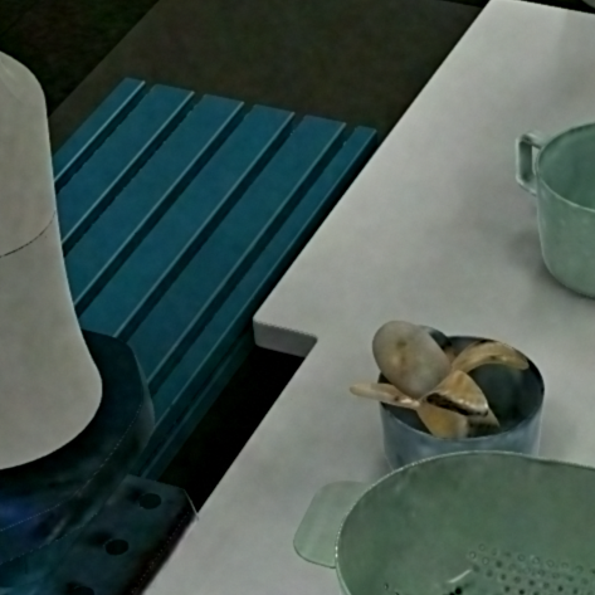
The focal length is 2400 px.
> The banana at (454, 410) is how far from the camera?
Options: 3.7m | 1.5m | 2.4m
1.5m
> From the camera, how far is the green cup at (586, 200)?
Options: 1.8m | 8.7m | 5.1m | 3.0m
1.8m
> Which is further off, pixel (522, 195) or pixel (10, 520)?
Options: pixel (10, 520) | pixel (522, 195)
pixel (522, 195)
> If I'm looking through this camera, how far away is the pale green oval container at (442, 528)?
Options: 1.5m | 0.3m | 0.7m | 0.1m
1.5m
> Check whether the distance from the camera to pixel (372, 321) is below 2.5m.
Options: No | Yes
Yes
